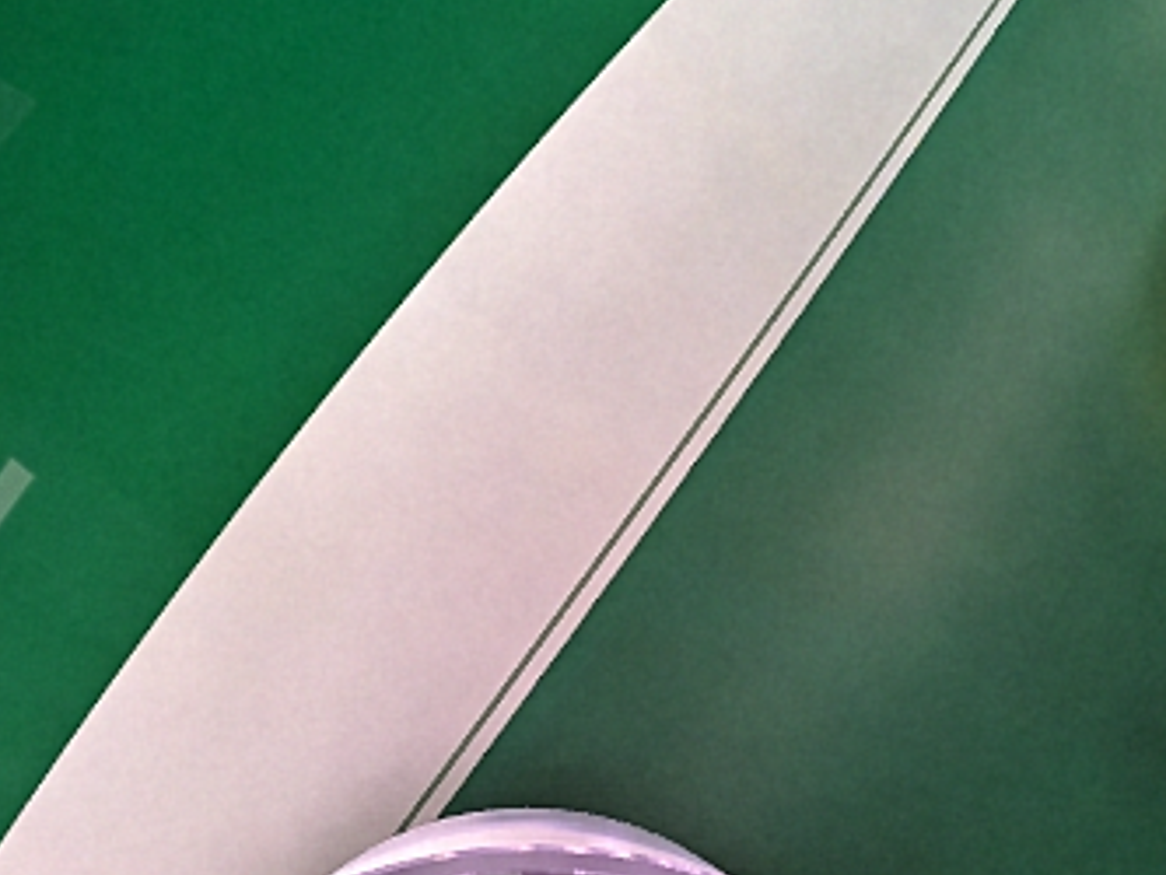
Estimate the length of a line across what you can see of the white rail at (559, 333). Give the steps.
Physical span ≈ 3.9 cm
Opposite edges: (445, 249), (710, 444)
Apparent span = √((710 − 445)² + (444 − 249)²) = 329 px
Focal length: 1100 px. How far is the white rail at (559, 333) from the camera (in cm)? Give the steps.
Depth = focal length × physical span / apparent span = 1100 × 3.9 / 329 = 13.0 cm
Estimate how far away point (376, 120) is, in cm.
13.5
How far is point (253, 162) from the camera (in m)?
0.135
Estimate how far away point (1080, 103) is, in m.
0.132
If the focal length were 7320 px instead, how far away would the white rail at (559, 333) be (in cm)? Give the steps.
Depth = focal length × physical span / apparent span = 7320 × 3.9 / 329 = 86.8 cm
